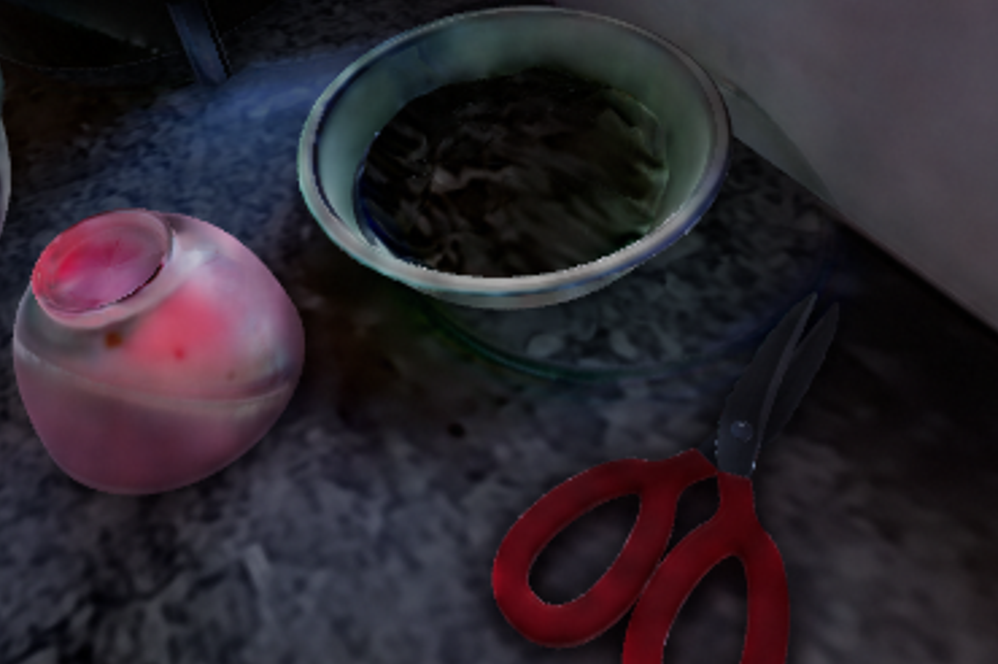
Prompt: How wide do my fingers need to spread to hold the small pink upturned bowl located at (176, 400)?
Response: From the image, the width of the small pink upturned bowl located at (176, 400) is estimated at 10.9 cm.

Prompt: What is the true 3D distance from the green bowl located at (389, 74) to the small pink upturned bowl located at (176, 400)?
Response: The green bowl located at (389, 74) and the small pink upturned bowl located at (176, 400) sit about 19.8 cm from each other.

